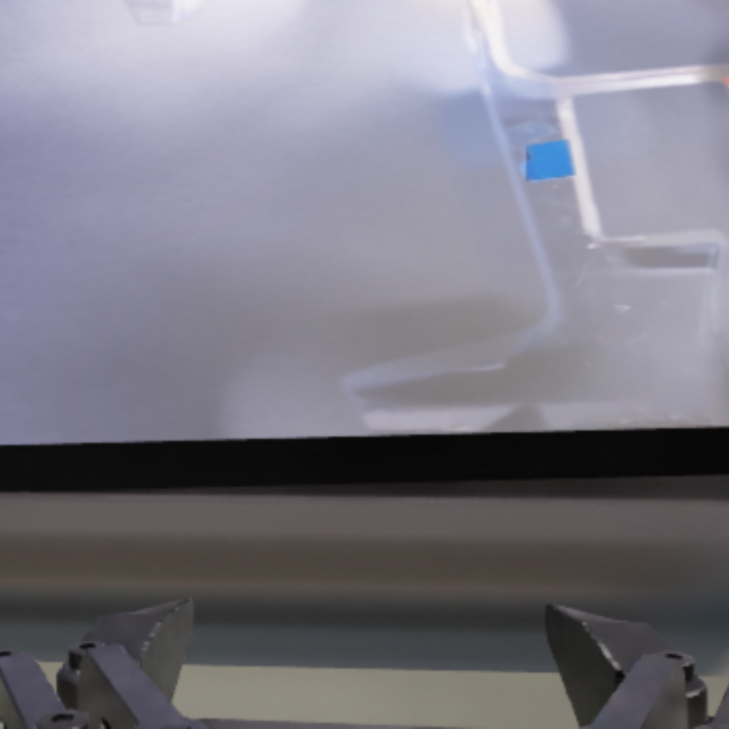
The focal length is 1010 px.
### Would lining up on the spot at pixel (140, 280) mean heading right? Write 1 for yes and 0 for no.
0

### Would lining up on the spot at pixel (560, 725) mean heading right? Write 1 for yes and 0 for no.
1

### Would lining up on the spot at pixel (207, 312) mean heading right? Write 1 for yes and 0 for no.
0

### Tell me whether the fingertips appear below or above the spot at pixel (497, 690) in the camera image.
above

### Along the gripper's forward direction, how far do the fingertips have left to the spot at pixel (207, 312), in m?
0.040 m

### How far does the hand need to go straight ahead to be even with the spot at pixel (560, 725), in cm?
27.4 cm

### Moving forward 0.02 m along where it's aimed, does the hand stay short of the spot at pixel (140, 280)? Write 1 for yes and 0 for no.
1

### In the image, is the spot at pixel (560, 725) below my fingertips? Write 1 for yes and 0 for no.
1

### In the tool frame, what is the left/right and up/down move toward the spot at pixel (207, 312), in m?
left 0.042 m / up 0.068 m

